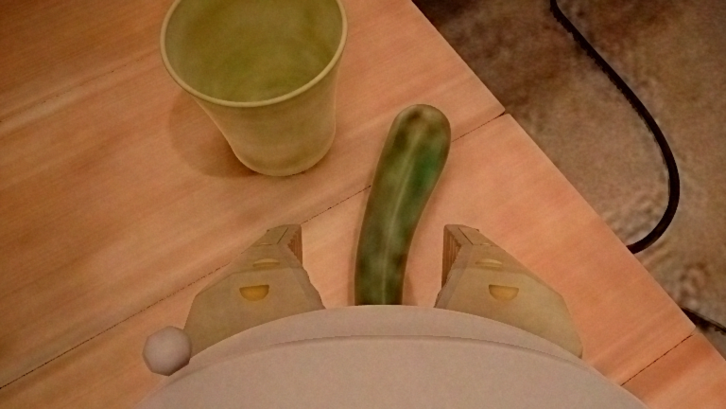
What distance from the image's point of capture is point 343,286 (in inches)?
10.30

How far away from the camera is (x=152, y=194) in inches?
11.20

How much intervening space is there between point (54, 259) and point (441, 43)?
250mm

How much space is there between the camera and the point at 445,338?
0.066 meters

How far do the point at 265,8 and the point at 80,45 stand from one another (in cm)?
14.6

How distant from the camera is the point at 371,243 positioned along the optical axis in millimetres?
245

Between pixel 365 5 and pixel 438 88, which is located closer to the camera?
pixel 438 88

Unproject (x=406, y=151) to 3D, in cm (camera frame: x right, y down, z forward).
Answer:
(2.1, -2.6, 25.5)

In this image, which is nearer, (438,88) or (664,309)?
(664,309)

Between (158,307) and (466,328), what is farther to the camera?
(158,307)

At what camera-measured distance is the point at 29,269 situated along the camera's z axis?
0.879 ft

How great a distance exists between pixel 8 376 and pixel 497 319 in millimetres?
242

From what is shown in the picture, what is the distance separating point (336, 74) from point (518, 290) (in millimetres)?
143

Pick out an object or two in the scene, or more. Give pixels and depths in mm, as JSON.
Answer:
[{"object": "green curved vegetable", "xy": [417, 171], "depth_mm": 253}]

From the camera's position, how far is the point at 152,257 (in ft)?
0.884

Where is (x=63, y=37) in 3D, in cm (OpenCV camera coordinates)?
(-18.9, -10.5, 33.1)

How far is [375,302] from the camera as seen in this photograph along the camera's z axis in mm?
235

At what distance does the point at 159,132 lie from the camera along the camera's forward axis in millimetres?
301
